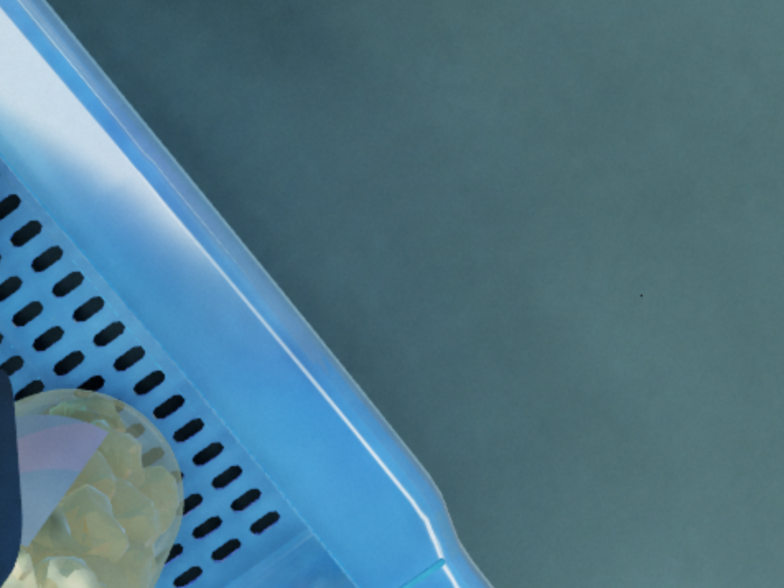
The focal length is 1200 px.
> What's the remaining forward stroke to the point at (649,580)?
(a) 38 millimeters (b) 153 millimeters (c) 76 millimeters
b
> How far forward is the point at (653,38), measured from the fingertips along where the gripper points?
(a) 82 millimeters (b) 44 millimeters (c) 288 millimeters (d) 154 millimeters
d
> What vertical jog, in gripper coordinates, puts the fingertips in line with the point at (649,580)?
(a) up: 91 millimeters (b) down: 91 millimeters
b
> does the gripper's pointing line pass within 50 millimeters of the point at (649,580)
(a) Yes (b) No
b
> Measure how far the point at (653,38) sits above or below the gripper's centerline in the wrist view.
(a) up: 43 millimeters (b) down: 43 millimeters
a
